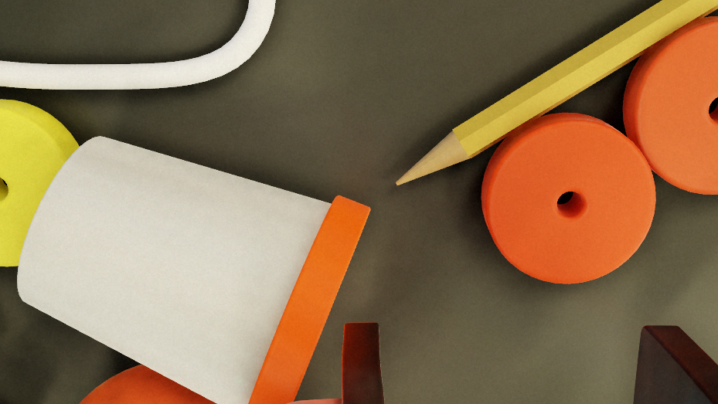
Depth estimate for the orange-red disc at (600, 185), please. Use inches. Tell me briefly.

The orange-red disc at (600, 185) sits 6.8 inches from the camera.

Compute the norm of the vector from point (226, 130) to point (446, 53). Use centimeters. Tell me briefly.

Point (226, 130) and point (446, 53) are 5.0 centimeters apart.

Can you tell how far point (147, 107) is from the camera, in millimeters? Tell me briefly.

Point (147, 107) sits 179 millimeters from the camera.

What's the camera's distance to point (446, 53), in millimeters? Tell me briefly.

The estimated depth of point (446, 53) from the camera is 175 millimeters.

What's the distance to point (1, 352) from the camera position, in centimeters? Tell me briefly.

From where the picture was taken, point (1, 352) is about 19.6 centimeters away.

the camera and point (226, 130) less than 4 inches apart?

no

